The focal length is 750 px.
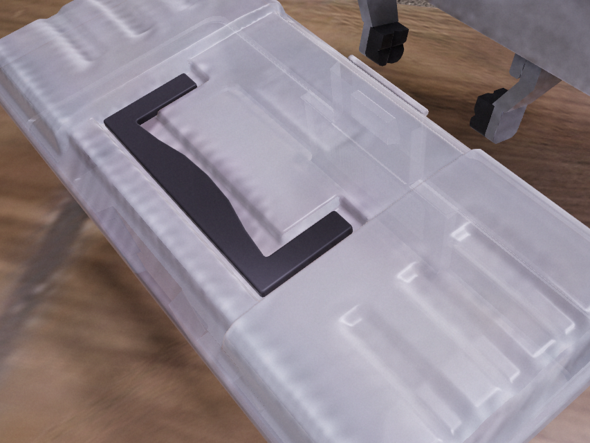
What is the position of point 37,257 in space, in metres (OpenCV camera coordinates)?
(-0.141, 0.020, 0.415)

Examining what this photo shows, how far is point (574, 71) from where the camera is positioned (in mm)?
276

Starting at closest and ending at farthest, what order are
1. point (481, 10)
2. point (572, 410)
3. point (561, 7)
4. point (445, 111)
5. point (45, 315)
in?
point (561, 7) < point (481, 10) < point (572, 410) < point (45, 315) < point (445, 111)

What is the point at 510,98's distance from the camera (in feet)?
1.027

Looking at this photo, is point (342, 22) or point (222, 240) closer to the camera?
point (222, 240)

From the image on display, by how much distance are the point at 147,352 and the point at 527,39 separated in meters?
0.226

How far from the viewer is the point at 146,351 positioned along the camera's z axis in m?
0.371

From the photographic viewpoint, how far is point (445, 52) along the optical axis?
47.2 cm

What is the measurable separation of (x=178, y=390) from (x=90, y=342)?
55 millimetres

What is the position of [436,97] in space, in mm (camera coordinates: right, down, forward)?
(85, -74, 450)

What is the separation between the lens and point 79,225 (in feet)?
1.394

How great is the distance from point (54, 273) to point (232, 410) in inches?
5.17

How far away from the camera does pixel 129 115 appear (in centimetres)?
32.8

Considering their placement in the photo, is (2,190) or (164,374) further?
(2,190)

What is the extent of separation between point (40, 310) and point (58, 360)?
0.033 m

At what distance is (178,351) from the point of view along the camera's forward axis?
1.210ft

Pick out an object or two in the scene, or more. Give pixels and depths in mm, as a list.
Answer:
- clear plastic container [463,328]: 244 mm

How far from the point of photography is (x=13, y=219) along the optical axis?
1.425 feet
